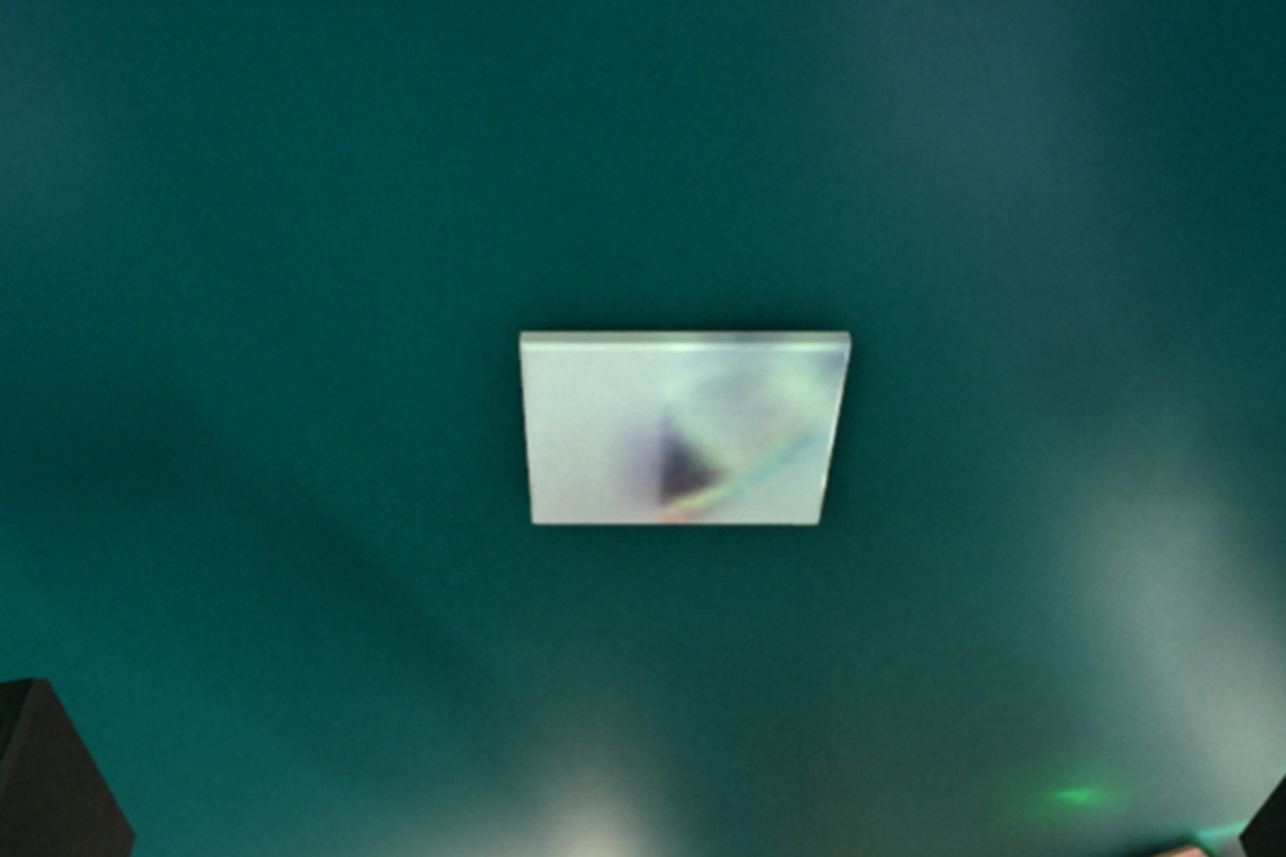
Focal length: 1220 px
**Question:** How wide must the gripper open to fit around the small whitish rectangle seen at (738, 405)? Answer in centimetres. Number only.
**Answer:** 3.4

